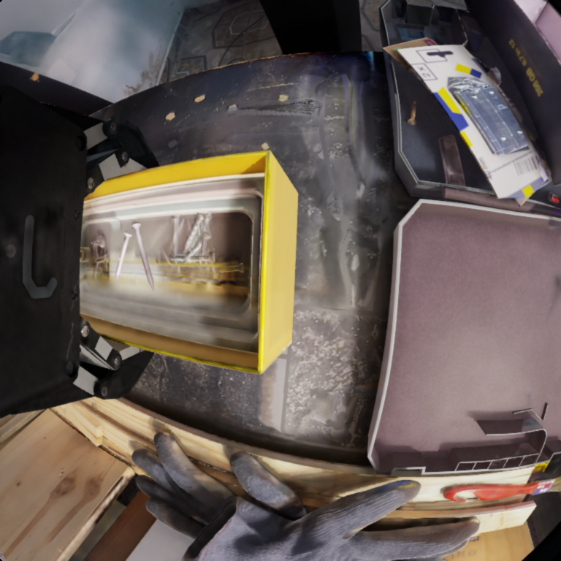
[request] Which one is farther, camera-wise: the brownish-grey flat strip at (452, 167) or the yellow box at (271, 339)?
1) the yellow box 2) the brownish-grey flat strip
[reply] 2
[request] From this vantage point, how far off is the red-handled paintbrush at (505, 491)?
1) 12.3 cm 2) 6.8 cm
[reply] 1
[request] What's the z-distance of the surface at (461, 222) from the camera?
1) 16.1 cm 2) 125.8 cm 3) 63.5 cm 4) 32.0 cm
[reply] 1
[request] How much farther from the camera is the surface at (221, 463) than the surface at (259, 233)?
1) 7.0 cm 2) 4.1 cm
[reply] 1
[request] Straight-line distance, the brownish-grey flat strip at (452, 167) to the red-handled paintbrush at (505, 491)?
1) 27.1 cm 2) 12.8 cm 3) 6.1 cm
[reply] 1
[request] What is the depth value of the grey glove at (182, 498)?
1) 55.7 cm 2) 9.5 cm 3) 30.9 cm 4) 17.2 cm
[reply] 4
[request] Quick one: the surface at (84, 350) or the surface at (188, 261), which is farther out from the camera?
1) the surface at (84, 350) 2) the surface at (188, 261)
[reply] 2
